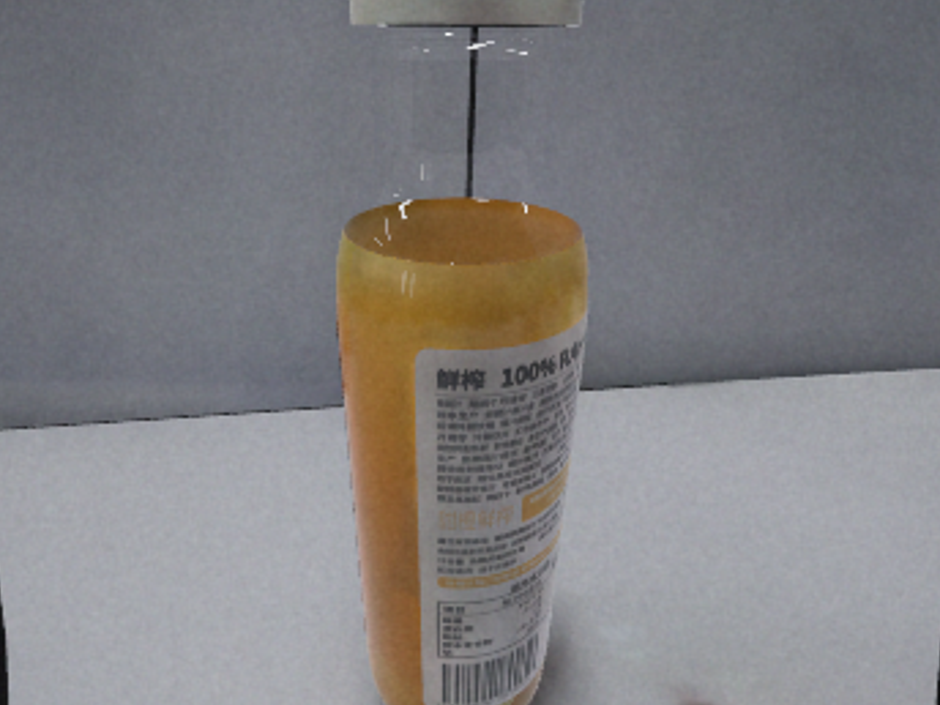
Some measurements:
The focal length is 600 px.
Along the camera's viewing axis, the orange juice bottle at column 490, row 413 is 4.4 in out.
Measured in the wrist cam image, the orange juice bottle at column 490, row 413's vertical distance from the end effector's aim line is 0.5 in up.
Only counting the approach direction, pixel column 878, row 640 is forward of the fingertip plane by 4.8 in.
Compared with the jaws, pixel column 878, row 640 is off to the right.
